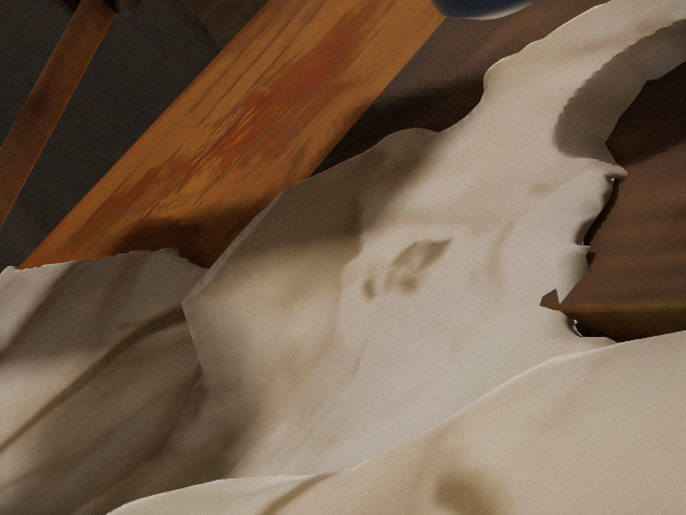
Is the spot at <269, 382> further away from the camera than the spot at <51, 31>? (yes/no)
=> No.
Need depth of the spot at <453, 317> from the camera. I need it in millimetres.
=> 511 mm.
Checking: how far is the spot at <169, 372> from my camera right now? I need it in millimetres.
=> 622 mm.
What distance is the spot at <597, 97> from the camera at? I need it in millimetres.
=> 546 mm.
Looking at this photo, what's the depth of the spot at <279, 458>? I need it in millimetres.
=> 521 mm.
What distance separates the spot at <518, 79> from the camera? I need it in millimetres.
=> 579 mm.
